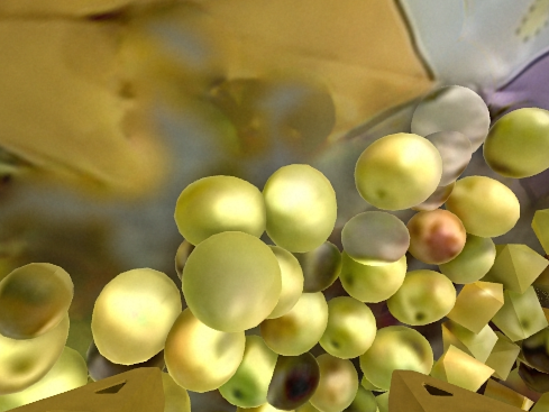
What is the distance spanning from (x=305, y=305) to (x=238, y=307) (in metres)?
0.062

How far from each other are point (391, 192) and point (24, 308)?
0.159 m

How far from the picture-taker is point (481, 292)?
0.750ft

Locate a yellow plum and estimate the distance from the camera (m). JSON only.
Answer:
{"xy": [5, 367], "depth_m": 0.132}

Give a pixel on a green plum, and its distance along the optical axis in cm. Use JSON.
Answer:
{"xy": [239, 280], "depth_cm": 12.7}

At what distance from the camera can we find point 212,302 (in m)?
0.128

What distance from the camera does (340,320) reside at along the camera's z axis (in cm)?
19.3

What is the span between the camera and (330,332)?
19.3cm

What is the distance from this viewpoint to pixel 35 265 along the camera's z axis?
0.446 feet

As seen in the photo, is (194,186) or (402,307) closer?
(194,186)

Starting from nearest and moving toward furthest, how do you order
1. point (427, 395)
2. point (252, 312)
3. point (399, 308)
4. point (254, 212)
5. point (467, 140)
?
point (427, 395), point (252, 312), point (254, 212), point (467, 140), point (399, 308)

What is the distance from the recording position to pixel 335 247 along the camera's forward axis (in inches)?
7.46

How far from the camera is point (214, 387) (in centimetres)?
15.6

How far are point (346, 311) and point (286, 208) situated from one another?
0.082m

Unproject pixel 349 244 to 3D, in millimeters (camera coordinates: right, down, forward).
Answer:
(37, 19, 172)

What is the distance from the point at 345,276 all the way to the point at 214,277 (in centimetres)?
9.0

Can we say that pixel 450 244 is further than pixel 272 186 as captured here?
Yes

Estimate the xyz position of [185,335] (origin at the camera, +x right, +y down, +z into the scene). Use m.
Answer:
(-0.037, 0.055, 0.151)

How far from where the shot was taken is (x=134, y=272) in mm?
160
